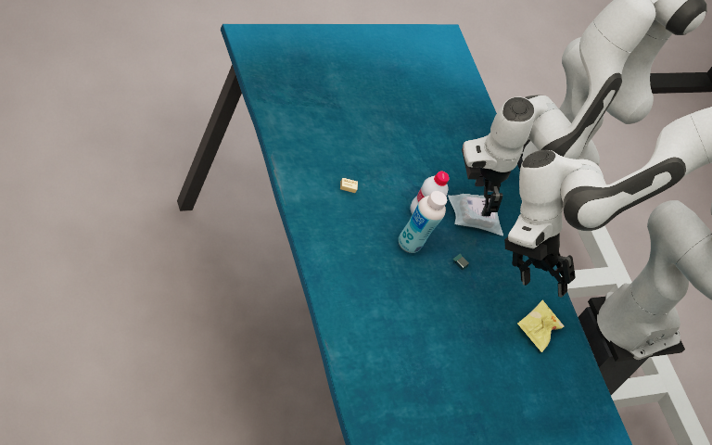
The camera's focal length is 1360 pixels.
Input: From the camera, how far is the yellow snack bag at (540, 320)? (Unit: meters)
Output: 3.21 meters
Input: Estimate how far the yellow snack bag at (540, 320) lies from the spot at (413, 299) in the physical scene. (Unit: meters)
Output: 0.31 meters
Input: From where this photo was taken, how far away is the spot at (413, 299)? (Unit: meters)
Output: 3.15 meters
Input: Judge whether the spot at (44, 143) lies more than 6 meters away from the camera. Write 1 for yes and 0 for no.
Output: 0
Input: How far off is the spot at (260, 106) from whoever took this picture? (Unit: meters)
Output: 3.34 meters
Input: please estimate depth for the spot at (72, 49)
(Unit: meters)
Output: 4.21 meters
